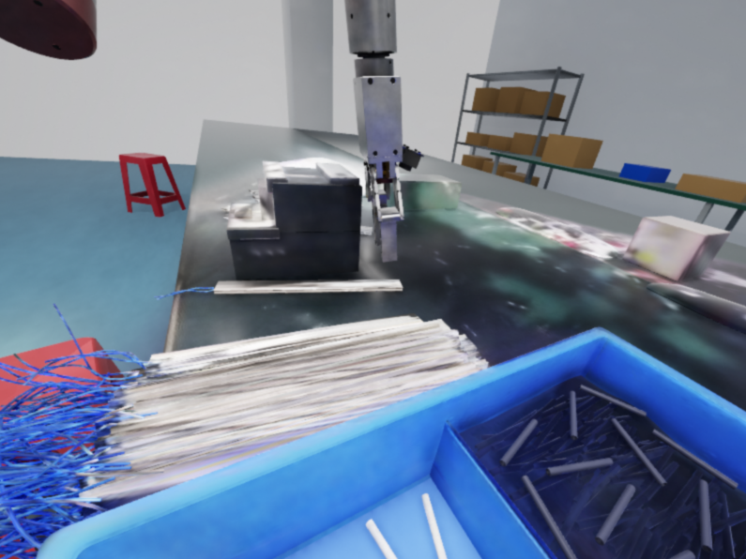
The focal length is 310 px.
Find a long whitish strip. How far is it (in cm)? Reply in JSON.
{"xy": [225, 410], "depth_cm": 21.0}
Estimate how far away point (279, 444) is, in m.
0.200
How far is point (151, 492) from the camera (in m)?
0.170
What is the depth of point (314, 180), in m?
0.454
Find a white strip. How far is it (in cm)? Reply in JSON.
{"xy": [376, 285], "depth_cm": 48.4}
